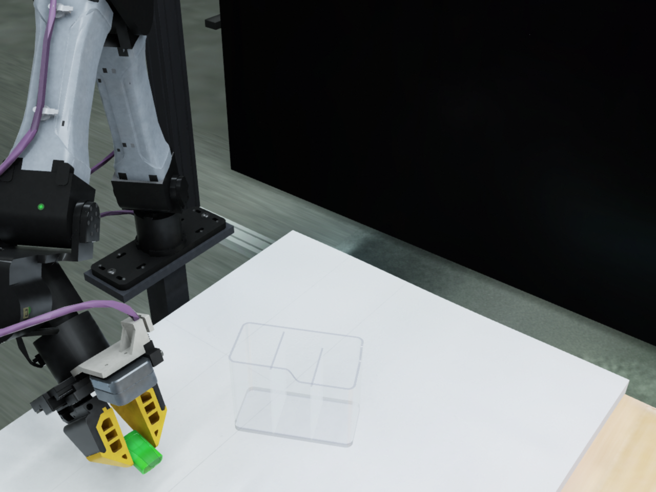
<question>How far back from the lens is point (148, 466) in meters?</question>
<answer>0.723</answer>
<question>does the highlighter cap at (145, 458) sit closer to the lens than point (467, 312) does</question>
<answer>yes</answer>
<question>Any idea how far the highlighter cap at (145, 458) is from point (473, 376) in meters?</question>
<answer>0.383</answer>
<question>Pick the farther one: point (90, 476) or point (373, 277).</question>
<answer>point (373, 277)</answer>
